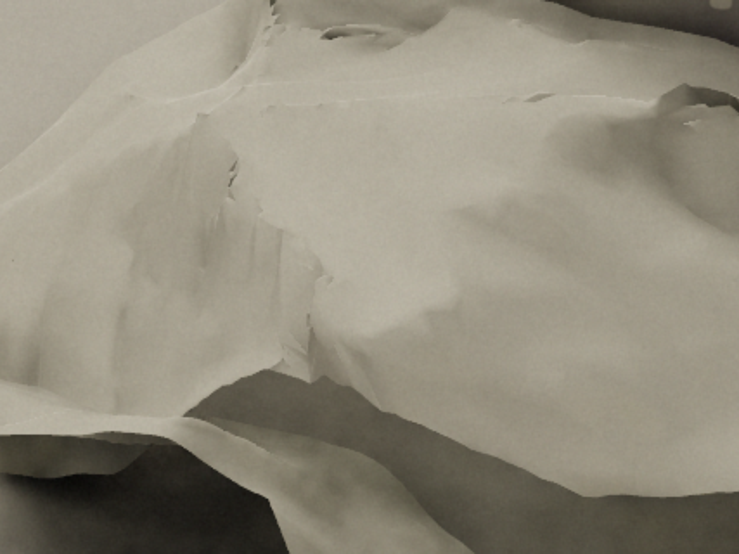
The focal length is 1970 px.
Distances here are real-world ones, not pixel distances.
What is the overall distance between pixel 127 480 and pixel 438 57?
103mm

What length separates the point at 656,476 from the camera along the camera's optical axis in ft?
0.999

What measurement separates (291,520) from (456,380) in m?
0.036

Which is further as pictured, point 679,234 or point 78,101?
point 78,101

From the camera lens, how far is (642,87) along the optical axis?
0.381 metres

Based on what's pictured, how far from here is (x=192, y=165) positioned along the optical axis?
35.3cm

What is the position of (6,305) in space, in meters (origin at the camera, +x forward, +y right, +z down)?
(0.390, -0.072, 0.006)

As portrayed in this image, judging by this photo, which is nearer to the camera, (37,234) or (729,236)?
(729,236)

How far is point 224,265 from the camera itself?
338 millimetres

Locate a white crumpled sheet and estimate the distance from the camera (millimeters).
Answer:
[308, 497], 328 millimeters

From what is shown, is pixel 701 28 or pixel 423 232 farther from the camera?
pixel 701 28

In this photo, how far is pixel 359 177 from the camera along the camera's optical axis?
13.05 inches

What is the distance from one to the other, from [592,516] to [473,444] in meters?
0.064

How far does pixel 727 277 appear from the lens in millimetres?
331

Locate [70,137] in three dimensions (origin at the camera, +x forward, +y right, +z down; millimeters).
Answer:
(428, -65, -30)

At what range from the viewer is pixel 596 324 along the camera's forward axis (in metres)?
0.315

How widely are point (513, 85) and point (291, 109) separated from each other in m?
0.042

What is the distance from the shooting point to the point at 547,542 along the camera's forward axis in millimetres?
355
